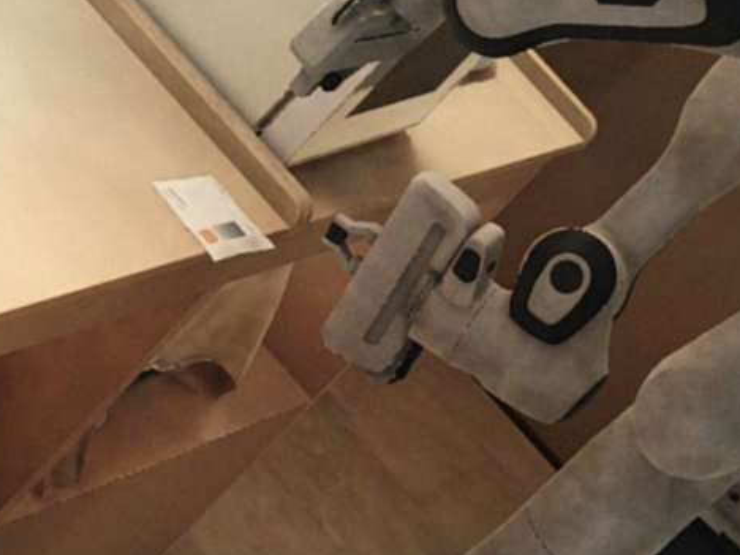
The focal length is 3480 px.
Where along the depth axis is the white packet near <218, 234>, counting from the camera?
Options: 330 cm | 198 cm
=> 330 cm
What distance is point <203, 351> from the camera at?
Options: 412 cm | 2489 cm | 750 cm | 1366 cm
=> 412 cm
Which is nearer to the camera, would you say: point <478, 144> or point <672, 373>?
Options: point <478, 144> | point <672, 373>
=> point <672, 373>
